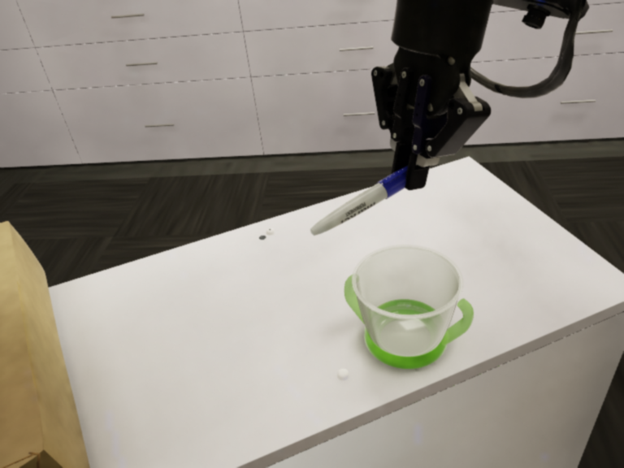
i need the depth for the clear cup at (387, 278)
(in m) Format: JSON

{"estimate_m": 0.47}

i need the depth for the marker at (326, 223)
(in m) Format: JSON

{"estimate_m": 0.46}

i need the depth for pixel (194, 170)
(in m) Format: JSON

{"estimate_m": 2.13}

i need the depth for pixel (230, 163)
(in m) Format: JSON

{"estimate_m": 2.15}

